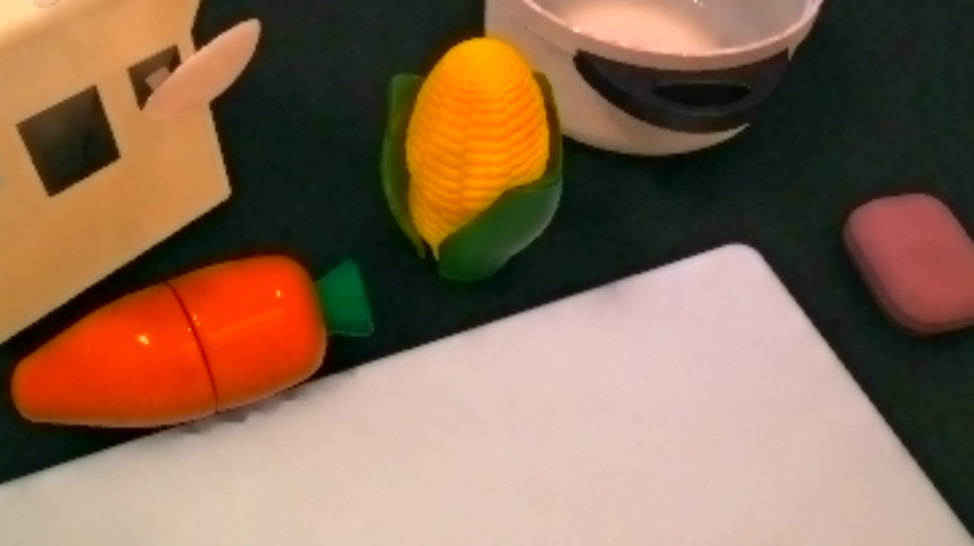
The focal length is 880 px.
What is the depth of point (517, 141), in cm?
21.4
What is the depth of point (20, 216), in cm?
20.7
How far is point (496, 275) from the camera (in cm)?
26.1
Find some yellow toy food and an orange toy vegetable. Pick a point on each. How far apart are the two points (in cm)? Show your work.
Yellow toy food: at (474, 197), depth ≈ 22.0 cm
Orange toy vegetable: at (238, 356), depth ≈ 20.3 cm
Gap in the image plane ≈ 6.4 cm
Depth gap = 22.0 - 20.3 = 1.7 cm
Total distance = √(gap in the image plane² + depth gap²) = √(6.4² + 1.7²) = 6.6 cm
